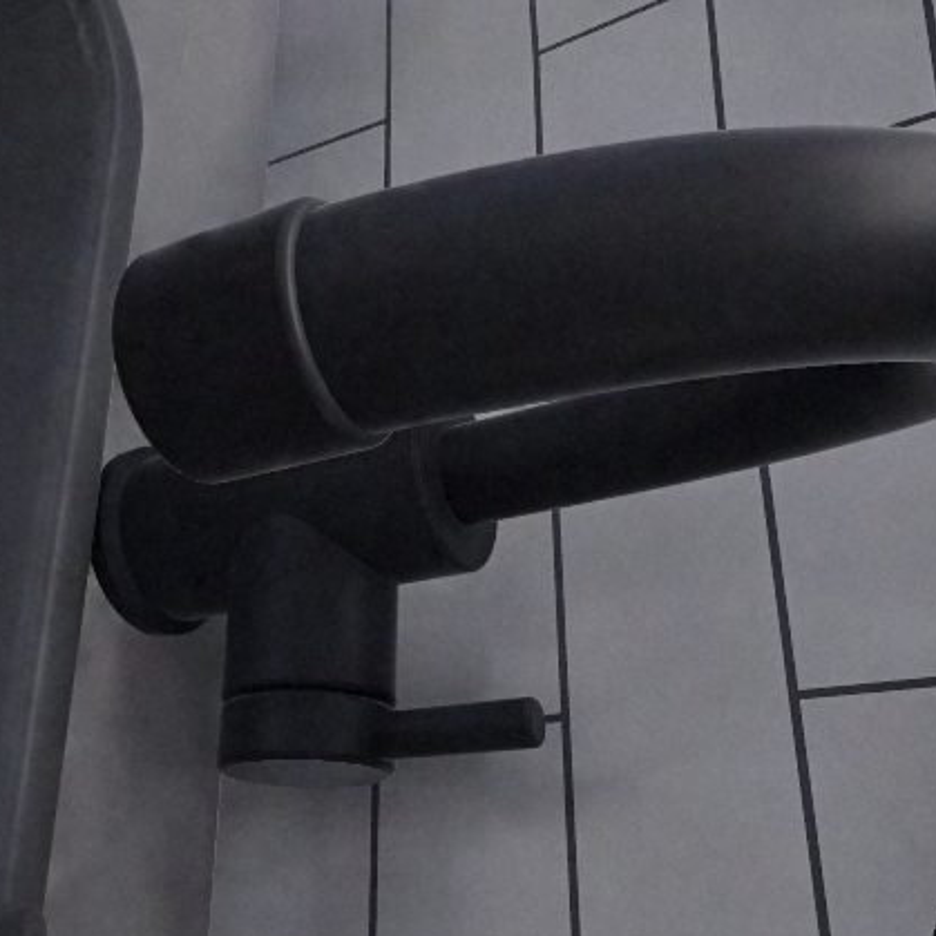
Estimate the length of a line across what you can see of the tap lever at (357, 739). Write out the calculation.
True span ≈ 5.1 cm
Opposite edges: (216, 739), (545, 739)
Apparent span = 545 − 216 = 329 px
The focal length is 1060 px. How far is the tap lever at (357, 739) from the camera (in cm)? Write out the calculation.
Depth = focal length × true span ÷ apparent span = 1060 × 5.1 ÷ 329 = 16.4 cm
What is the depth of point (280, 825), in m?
0.20
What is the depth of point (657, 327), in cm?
6.8
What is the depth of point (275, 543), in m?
0.17
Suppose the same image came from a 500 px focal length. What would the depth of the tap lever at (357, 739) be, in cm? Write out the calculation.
Depth = focal length × true span ÷ apparent span = 500 × 5.1 ÷ 329 = 7.8 cm
